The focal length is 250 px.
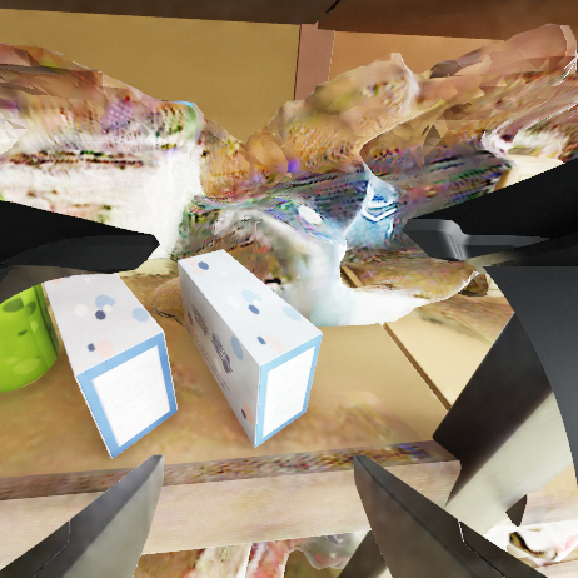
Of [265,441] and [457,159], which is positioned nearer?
[265,441]

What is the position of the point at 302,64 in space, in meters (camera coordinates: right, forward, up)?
(0.012, 0.332, 0.335)

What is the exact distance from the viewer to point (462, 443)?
0.145 metres

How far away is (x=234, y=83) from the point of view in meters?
0.325

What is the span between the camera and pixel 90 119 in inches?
5.96

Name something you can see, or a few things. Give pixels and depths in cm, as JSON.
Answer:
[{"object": "pale soap carton", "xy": [124, 362], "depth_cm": 10.0}, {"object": "light blue soap box", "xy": [222, 300], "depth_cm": 13.2}]

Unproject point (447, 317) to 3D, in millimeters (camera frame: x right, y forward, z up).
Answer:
(127, 253, -16)

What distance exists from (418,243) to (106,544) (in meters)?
0.095

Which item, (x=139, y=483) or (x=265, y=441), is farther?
(x=265, y=441)

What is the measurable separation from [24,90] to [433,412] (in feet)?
1.113

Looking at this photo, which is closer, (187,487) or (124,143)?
(187,487)

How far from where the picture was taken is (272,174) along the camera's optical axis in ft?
0.929

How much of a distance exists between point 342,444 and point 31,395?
177 millimetres

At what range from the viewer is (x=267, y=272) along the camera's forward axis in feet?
0.615

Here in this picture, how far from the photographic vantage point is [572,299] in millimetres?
16

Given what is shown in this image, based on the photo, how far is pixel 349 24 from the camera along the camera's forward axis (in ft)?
0.994

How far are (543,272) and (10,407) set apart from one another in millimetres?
215

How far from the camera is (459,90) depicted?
205 millimetres
